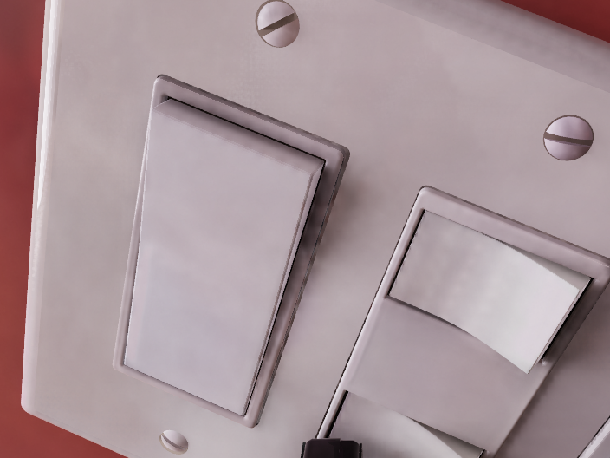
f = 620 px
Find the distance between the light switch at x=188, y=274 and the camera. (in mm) about 116 mm
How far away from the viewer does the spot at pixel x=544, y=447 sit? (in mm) about 112 mm
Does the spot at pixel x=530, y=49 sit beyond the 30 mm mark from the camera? yes
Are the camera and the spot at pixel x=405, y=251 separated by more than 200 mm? no
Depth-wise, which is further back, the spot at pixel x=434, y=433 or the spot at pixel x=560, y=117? the spot at pixel x=434, y=433
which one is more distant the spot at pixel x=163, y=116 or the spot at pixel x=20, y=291 the spot at pixel x=20, y=291
